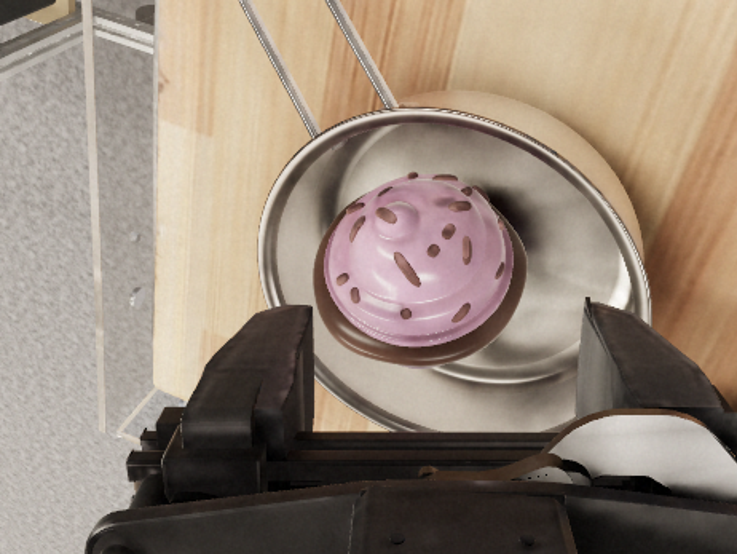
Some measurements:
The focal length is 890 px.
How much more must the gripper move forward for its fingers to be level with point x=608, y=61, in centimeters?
4.2 cm
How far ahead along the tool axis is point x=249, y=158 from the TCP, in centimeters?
8.0 cm
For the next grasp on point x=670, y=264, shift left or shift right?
Right
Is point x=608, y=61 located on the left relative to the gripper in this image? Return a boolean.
False
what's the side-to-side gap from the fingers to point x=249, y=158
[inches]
2.0 in left
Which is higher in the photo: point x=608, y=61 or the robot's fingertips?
Point x=608, y=61
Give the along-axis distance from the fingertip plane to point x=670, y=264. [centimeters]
4.6 cm
